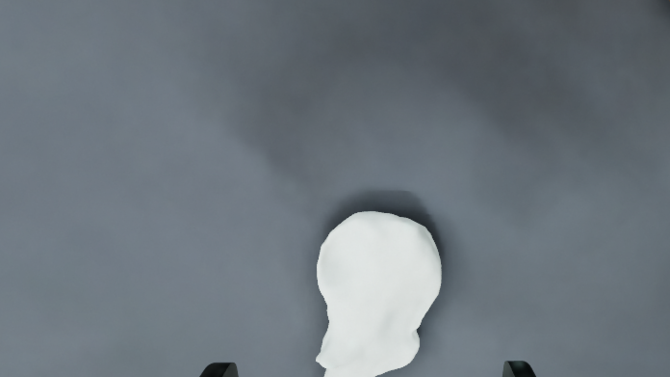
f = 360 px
Is the camera more than 30 centimeters away from point (181,325)?
A) Yes B) No
B

So how far away from us is point (396,197) in this picture?
A) 6.9 centimeters B) 3.2 centimeters C) 15.0 centimeters
C

Depth of point (401,289) from the viewer?
A) 27.9 centimeters B) 14.5 centimeters
B

How far into the scene is point (303,125), counting from the camera?
A) 14.8 centimeters B) 70.7 centimeters C) 32.4 centimeters
A

